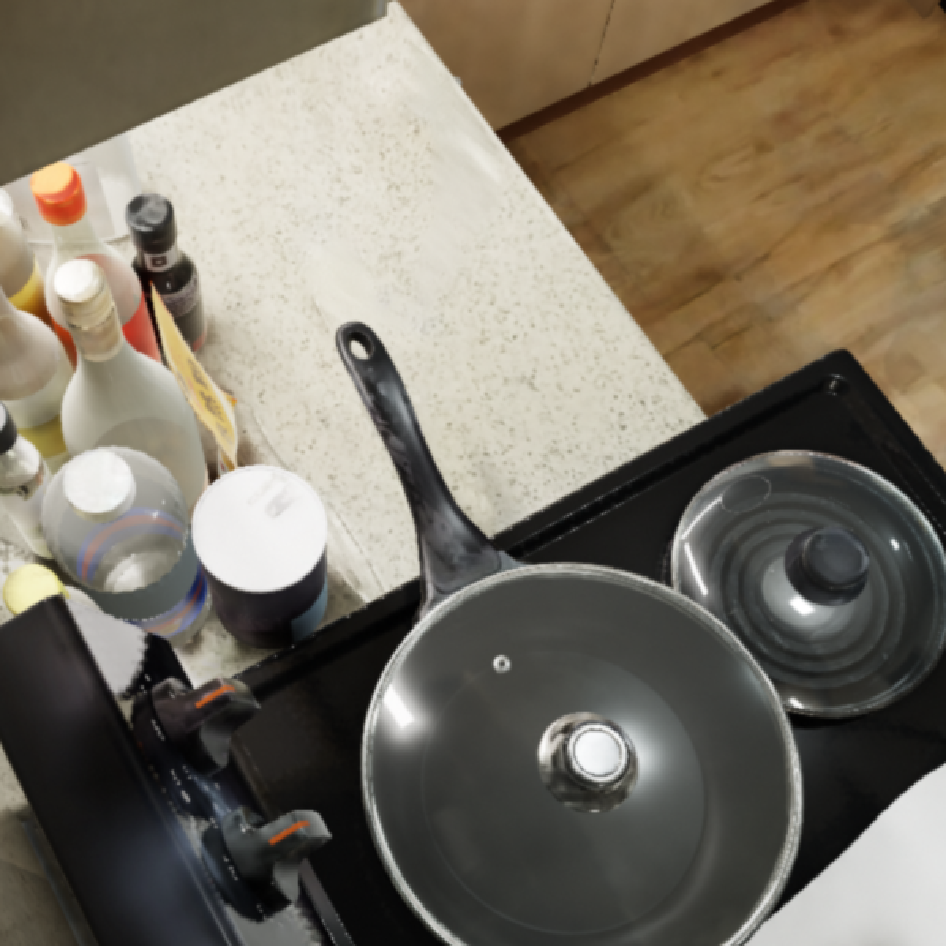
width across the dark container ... 8.2 centimeters
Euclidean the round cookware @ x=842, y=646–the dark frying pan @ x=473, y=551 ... 25.5 centimeters
